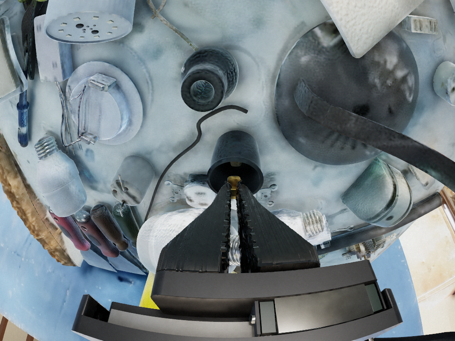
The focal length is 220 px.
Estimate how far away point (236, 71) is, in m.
0.12
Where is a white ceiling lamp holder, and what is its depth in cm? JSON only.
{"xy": [101, 83], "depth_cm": 12.8}
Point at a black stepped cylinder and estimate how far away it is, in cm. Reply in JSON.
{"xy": [203, 87], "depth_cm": 13.1}
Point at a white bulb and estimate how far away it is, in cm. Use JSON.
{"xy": [61, 200], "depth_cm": 17.5}
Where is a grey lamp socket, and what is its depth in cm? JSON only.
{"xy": [133, 191], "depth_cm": 17.3}
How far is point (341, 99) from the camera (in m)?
0.13
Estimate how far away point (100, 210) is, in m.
0.24
